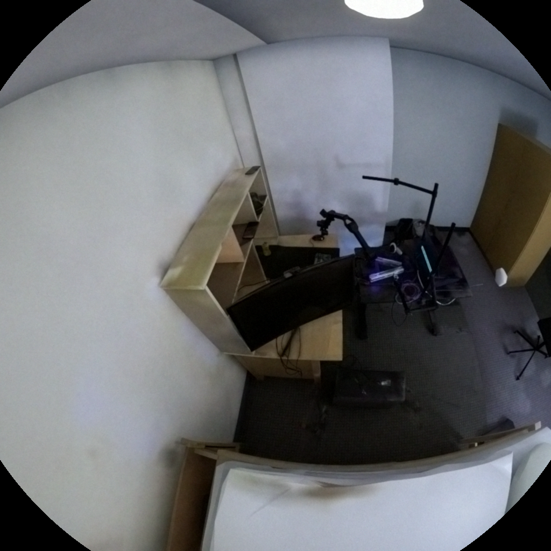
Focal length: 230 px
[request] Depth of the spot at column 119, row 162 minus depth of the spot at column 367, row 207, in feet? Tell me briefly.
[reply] Close to -4.8 ft.
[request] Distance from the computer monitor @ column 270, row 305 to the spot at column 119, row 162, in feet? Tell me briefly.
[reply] I get 3.3 ft.
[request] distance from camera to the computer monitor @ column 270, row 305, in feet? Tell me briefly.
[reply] About 3.9 ft.
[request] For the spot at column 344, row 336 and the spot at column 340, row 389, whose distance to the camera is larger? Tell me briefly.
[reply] the spot at column 344, row 336
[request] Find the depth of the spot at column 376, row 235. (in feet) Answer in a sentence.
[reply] The camera is 7.9 ft from the spot at column 376, row 235.
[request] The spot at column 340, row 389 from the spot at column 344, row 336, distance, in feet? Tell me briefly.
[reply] About 2.6 ft apart.
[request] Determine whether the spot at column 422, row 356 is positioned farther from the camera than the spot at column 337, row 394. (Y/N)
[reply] Y
